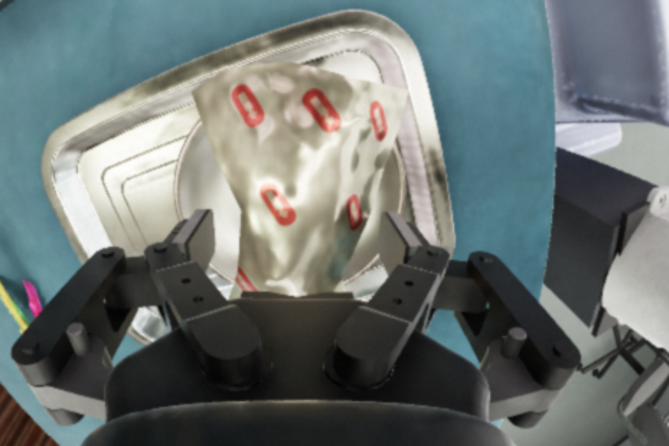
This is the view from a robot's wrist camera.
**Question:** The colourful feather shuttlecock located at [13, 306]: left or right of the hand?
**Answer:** Left

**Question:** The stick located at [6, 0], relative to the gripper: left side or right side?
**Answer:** Left

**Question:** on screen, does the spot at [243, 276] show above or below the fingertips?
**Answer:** Below

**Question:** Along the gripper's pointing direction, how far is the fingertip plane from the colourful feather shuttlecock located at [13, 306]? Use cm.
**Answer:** ~1.8 cm

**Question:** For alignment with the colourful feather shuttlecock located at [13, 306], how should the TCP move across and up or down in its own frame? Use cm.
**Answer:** Left 24.2 cm, down 9.1 cm

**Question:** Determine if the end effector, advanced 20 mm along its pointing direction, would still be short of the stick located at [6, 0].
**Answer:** Yes

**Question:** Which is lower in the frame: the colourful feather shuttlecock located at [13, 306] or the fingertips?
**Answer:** The colourful feather shuttlecock located at [13, 306]

